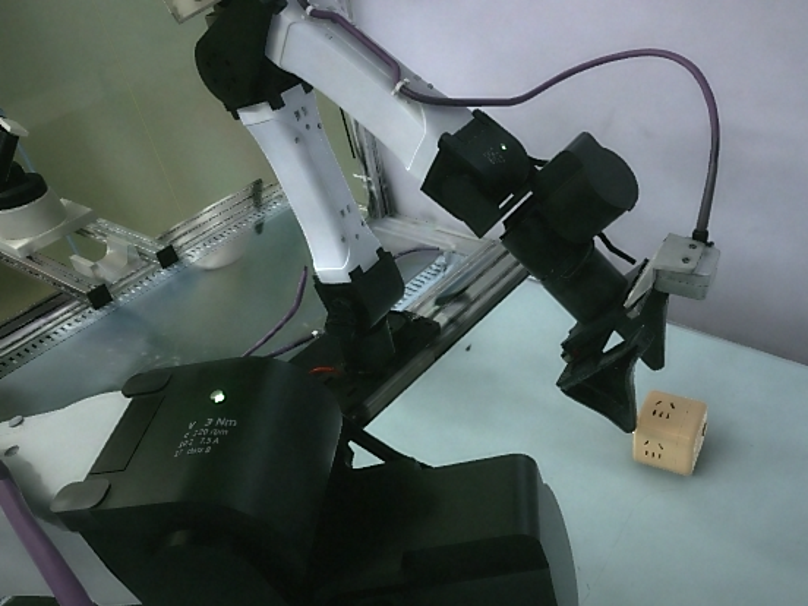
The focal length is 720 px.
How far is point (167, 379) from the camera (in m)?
0.253
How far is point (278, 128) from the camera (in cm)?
67.4
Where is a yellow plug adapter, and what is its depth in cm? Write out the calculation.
Pixel: (657, 439)
Endpoints: (658, 466), (679, 395)
Size in the image = sqrt((679 - 658)**2 + (466 - 395)**2) = 74 px
Actual size ~ 7.3 cm
Distance from the camera = focal length * actual size / size in the image = 720 * 7.3 / 74 = 71.0 cm
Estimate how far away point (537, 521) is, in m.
0.240
